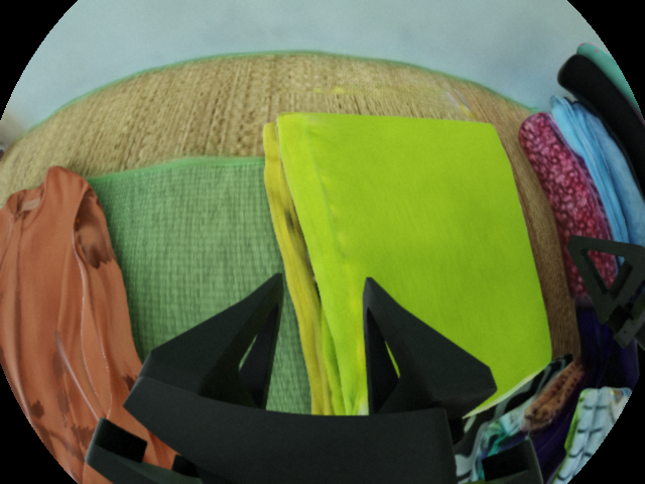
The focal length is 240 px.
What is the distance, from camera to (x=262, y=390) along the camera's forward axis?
0.270 ft

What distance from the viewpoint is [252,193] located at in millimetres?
204

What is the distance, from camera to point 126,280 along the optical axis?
0.533 feet

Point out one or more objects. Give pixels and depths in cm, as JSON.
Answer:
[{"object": "light blue folded garment", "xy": [567, 135], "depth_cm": 18.2}]

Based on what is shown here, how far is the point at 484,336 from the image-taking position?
0.154 m

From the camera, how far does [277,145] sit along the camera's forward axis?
8.36 inches

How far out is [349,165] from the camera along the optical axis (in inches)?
7.03

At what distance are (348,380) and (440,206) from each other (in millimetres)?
153

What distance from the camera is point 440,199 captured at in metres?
0.183

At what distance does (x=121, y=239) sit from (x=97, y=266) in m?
0.038

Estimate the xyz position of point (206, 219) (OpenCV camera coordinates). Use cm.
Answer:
(-10.2, -2.0, 19.0)

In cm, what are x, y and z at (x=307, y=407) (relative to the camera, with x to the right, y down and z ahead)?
(-1.1, 13.0, 15.5)

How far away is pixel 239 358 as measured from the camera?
59 mm

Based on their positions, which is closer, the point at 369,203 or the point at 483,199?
the point at 369,203

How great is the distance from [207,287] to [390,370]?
0.149 m

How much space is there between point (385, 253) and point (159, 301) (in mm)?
185

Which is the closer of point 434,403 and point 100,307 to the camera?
point 434,403

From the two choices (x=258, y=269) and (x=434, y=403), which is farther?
(x=258, y=269)
